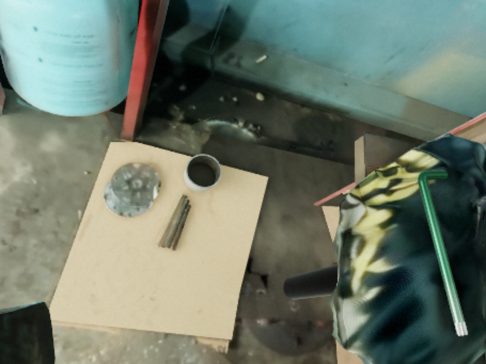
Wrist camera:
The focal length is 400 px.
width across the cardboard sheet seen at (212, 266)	34 cm
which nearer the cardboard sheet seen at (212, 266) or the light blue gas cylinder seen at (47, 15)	the light blue gas cylinder
